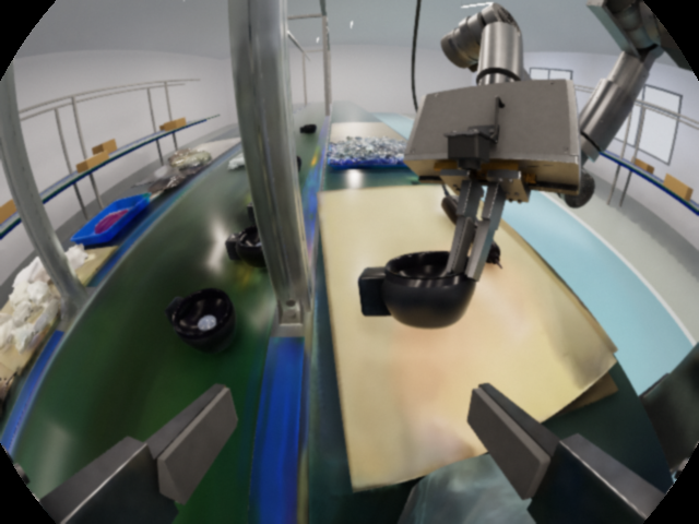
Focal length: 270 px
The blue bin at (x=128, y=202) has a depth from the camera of 67.7 cm.
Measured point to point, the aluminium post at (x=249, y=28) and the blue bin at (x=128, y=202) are 84.8 cm apart.
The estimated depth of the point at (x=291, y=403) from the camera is 23.1 cm.
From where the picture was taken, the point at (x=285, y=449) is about 19.3 cm away.
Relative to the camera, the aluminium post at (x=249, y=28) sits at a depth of 14.5 cm.
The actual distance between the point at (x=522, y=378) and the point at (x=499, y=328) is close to 6.8 cm.
